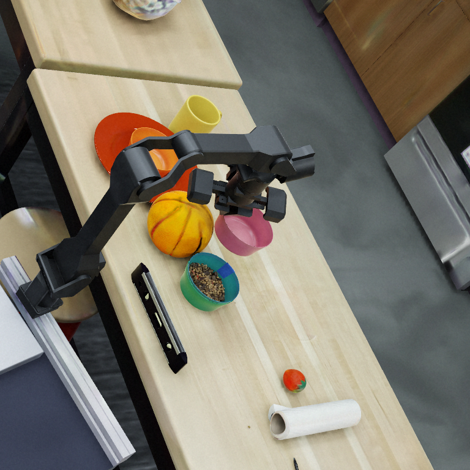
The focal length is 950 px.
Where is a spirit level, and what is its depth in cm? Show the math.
Pixel: (167, 330)
Opposite edges: (137, 267), (181, 368)
Size in pixels = √((181 - 137)² + (368 - 267)²) = 110 px
Actual size ≈ 21.9 cm
Distance from the camera = focal length × actual size / size in pixels = 950 × 21.9 / 110 = 189.1 cm
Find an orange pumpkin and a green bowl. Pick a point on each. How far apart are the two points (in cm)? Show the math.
Orange pumpkin: at (192, 234), depth ≈ 187.9 cm
Green bowl: at (232, 291), depth ≈ 191.3 cm
Offset in the image plane ≈ 14.1 cm
Depth offset = 191.3 - 187.9 = 3.4 cm
Total distance = √(offset in the image plane² + depth offset²) = √(14.1² + 3.4²) = 14.5 cm
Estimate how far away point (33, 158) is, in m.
3.309
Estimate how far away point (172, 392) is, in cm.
172.7
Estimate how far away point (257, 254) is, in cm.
208.0
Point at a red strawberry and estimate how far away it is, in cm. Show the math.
Pixel: (289, 377)
Opposite edges: (282, 380), (306, 380)
Size in pixels = 306 - 282 = 24 px
Actual size ≈ 4.7 cm
Distance from the camera = focal length × actual size / size in pixels = 950 × 4.7 / 24 = 186.0 cm
